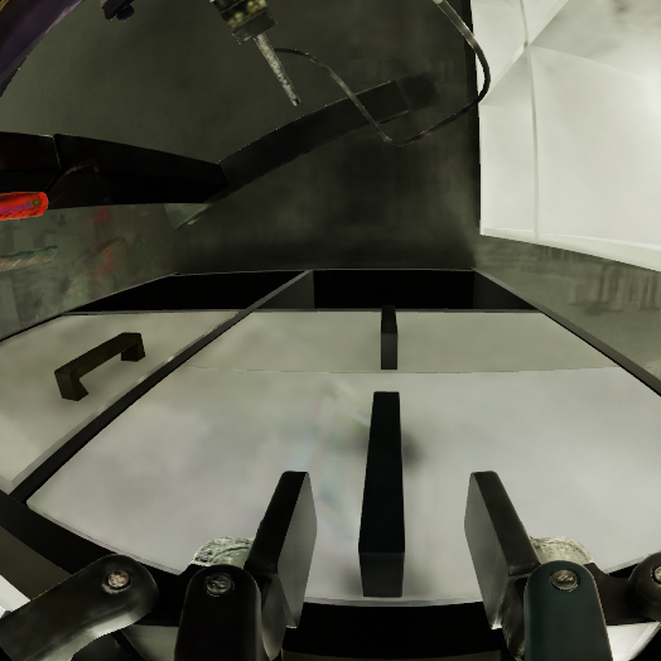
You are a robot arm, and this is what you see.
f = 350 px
Is the drawer @ (x=512, y=351) farther from the camera than the spot at pixel (x=242, y=410), or is it the other way around?
the drawer @ (x=512, y=351)
Is the spot at pixel (x=8, y=411) more distant from the camera than 0.1 metres? (yes/no)
yes
Is the spot at pixel (x=365, y=535) less than 0.1 metres away from where the picture was taken? (yes/no)
yes
Can you tell how far the spot at pixel (x=603, y=423) is from the camera? In metres, please.
Estimated at 0.14 metres.
Does the gap between the lens and the spot at pixel (x=420, y=445) exceed 0.08 metres? (yes/no)
yes
I'd like the distance from the camera to the spot at pixel (x=517, y=333). In metres, please.
0.29 metres, roughly.
In this photo, does the spot at pixel (x=439, y=448) lie less than 0.3 metres from the point the shot was taken from? (yes/no)
yes
